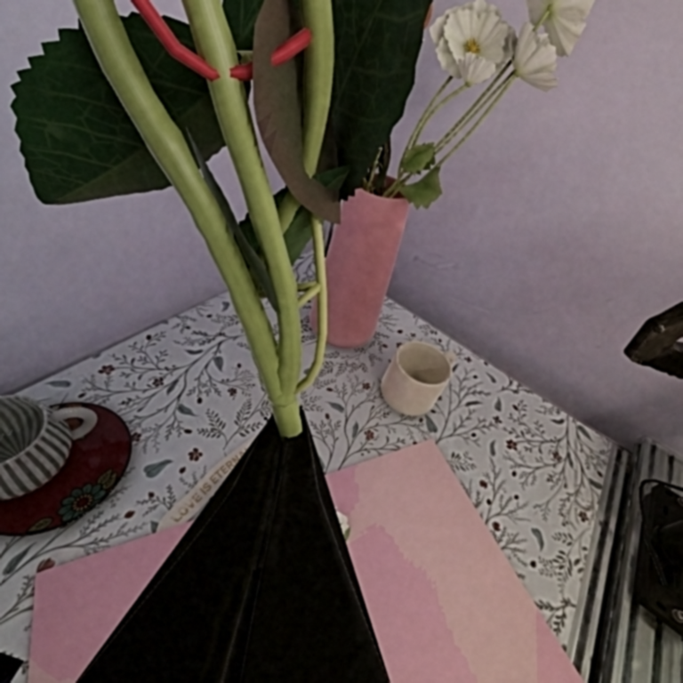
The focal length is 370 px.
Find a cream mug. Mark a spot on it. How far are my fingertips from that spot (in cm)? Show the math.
Where the fingertips would meet: at (293, 427), depth ~ 11.2 cm
Cream mug: at (410, 380), depth ~ 53.5 cm
Ahead = object depth - fingertip depth = 53.5 - 11.2 = 42.3 cm
Right of the fingertips ~ 11.4 cm
Down from the fingertips ~ 3.0 cm
Straight-line distance = sqrt(ahead**2 + right**2 + down**2) = sqrt(42.3**2 + 11.4**2 + 3.0**2) = 43.9 cm
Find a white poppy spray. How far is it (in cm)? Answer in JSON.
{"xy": [468, 49], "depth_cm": 41.1}
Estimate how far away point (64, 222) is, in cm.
42.3
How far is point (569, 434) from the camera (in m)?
0.637
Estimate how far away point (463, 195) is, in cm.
66.5
